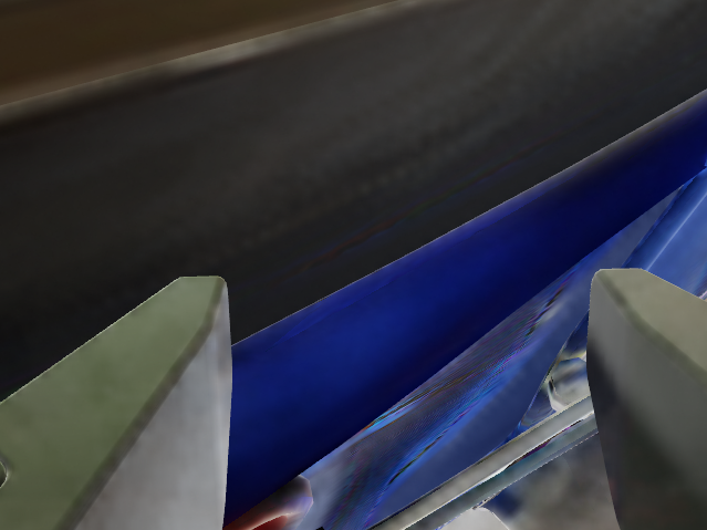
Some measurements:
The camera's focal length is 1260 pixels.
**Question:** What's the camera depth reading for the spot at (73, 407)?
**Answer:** 79 mm

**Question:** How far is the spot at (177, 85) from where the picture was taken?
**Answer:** 133 mm

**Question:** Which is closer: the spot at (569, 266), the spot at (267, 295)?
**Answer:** the spot at (569, 266)

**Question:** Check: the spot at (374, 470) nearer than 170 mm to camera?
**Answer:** no

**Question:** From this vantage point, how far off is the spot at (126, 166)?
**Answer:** 143 mm

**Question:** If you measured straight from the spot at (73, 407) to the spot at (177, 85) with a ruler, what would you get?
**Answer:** 61 mm

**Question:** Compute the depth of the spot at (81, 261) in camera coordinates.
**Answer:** 158 mm

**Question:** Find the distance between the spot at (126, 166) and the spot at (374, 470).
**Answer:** 187 mm

